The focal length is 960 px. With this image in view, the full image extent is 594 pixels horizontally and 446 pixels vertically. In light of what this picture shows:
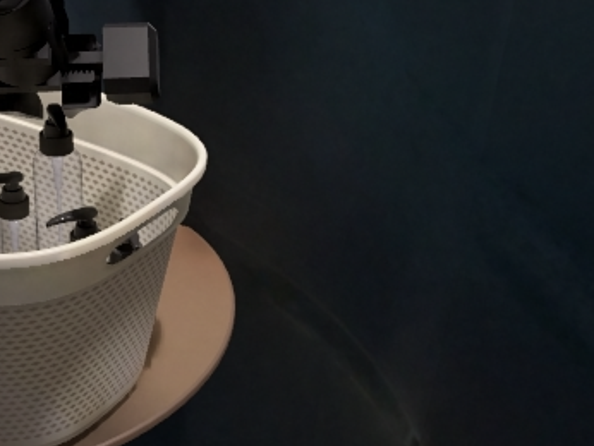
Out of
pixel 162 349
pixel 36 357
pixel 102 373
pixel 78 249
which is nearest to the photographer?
pixel 78 249

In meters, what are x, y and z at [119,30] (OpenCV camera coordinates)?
(-0.137, -0.149, 0.755)

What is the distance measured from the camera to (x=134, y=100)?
0.759 meters

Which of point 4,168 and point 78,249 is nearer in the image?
point 78,249

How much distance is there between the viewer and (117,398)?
2.738ft

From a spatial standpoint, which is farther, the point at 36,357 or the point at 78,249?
the point at 36,357

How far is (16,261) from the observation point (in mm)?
640

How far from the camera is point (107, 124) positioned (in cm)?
88.5

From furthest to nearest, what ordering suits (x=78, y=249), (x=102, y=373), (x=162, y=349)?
(x=162, y=349) > (x=102, y=373) > (x=78, y=249)

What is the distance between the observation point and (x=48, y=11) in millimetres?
684

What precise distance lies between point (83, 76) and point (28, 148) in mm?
198

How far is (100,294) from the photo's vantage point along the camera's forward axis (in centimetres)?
72.0

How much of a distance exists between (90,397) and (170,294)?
0.730ft

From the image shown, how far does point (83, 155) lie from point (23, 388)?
0.250 meters

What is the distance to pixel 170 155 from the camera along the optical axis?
0.850m

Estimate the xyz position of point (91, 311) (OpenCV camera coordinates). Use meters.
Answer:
(-0.149, 0.064, 0.724)

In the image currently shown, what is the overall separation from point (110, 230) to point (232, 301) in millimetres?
336

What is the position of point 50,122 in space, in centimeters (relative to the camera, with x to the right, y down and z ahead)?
(-20.5, -8.4, 82.9)

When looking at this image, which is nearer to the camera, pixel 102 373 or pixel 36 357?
pixel 36 357

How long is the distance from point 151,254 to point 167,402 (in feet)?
0.531

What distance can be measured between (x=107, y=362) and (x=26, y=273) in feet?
0.497

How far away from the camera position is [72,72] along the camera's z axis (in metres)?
0.762

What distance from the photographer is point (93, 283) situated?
2.287ft
